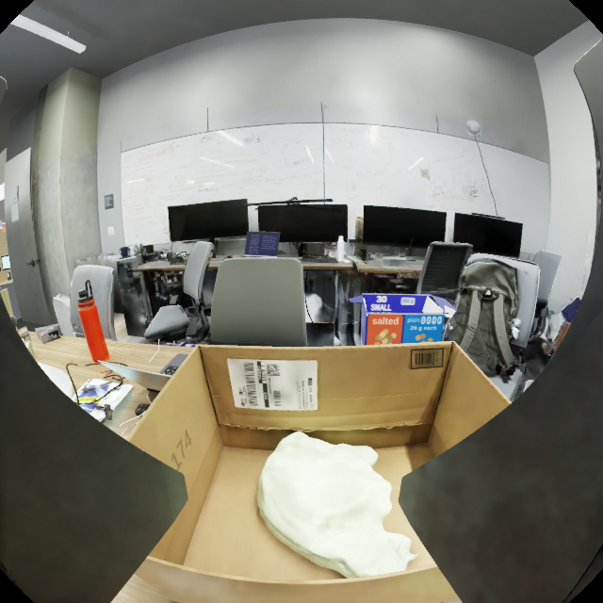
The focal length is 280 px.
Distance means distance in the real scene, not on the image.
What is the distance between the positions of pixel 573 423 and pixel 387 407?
19.71 inches

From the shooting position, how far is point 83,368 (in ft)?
2.624

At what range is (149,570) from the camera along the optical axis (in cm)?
13.8

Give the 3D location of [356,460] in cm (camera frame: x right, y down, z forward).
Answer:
(9.4, 27.0, 41.3)

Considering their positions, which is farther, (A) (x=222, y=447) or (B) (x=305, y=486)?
(A) (x=222, y=447)

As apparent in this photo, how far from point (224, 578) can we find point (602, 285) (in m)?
0.232

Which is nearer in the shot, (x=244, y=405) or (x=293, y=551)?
(x=293, y=551)

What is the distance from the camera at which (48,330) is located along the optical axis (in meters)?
1.006

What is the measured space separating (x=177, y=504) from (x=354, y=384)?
419mm

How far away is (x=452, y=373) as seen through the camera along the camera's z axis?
17.01 inches

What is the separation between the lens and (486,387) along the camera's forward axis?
32.5cm

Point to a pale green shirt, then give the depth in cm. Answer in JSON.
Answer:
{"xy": [324, 495], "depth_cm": 35.2}

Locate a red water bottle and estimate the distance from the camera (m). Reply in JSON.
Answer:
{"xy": [99, 345], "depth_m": 0.831}

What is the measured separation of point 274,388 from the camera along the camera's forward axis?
1.522 feet

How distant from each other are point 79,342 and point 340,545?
1323mm

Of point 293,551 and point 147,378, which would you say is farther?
point 147,378

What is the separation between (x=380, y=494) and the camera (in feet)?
1.149

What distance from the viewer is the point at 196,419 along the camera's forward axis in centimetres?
40.7

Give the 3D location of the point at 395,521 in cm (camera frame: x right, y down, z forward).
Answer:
(15.8, 37.2, 34.7)
